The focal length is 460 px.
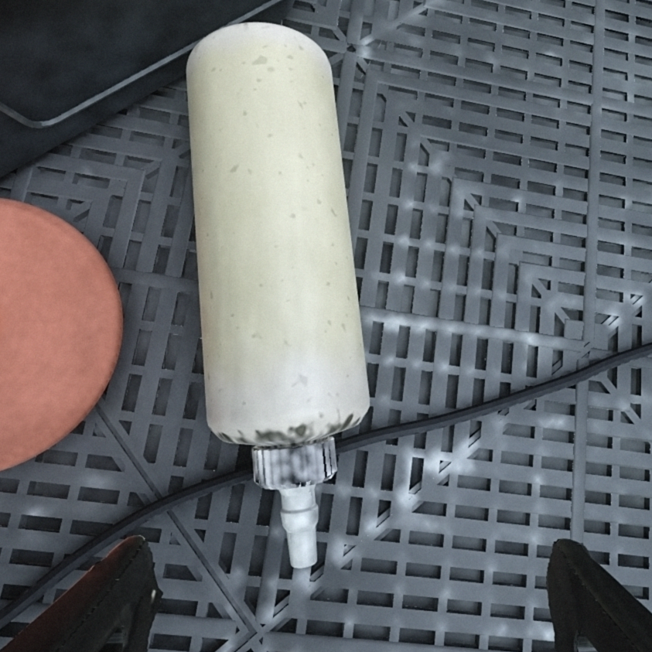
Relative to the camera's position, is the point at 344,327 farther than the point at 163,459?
No

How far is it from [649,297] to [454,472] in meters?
0.14

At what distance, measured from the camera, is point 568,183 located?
234 mm

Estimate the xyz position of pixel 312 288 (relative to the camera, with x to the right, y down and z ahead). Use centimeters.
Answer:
(-0.4, -1.3, 15.6)

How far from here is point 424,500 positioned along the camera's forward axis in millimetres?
208

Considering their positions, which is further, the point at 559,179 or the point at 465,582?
the point at 559,179

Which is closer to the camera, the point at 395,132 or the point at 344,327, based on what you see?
the point at 344,327

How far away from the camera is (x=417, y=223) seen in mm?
229

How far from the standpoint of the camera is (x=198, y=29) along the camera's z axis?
0.649 feet

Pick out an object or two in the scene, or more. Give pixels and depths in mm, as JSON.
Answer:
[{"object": "cream cylindrical bottle", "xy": [282, 263], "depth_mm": 154}, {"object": "black power cord", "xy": [452, 420], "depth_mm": 207}]

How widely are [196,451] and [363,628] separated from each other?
106 millimetres

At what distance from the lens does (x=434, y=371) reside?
21.6 centimetres

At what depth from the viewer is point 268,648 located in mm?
196

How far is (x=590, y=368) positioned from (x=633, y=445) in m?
0.05

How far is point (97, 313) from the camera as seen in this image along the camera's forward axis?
179 mm

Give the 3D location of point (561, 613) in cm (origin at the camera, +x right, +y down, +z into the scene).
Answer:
(4.4, 5.3, 8.5)

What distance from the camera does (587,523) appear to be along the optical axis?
0.22m

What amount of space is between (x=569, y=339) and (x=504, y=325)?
3.3 cm
